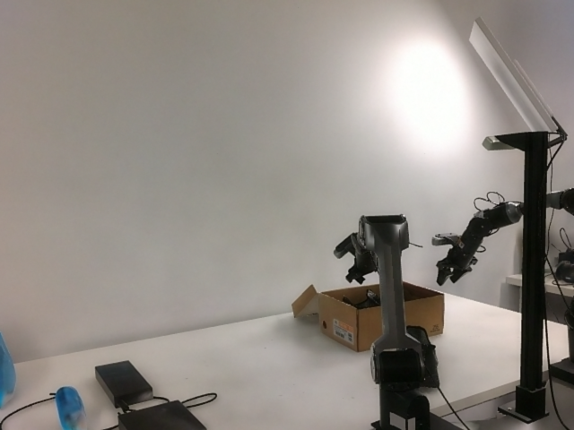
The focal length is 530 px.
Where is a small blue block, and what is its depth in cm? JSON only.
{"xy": [69, 415], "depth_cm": 103.8}
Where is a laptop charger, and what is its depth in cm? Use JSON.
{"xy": [122, 374], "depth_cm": 128.9}
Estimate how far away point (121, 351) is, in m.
1.529
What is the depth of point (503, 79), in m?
1.932
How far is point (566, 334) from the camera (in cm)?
158.1
